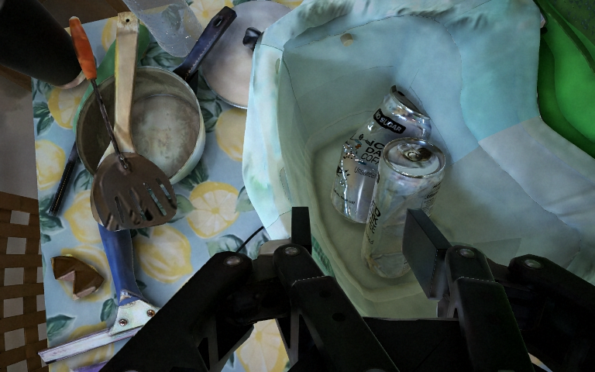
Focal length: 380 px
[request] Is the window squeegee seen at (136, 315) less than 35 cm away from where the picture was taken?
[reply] no
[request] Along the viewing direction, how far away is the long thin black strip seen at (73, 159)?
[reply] 50.8 cm
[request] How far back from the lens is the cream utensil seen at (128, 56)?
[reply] 47.0 cm
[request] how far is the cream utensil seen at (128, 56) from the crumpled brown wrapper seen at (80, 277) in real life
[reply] 28.2 cm
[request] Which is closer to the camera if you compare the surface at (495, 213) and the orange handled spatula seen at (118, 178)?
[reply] the surface at (495, 213)
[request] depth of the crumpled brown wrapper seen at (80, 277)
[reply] 47.3 cm
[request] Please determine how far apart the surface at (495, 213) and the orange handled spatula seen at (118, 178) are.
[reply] 40.1 cm
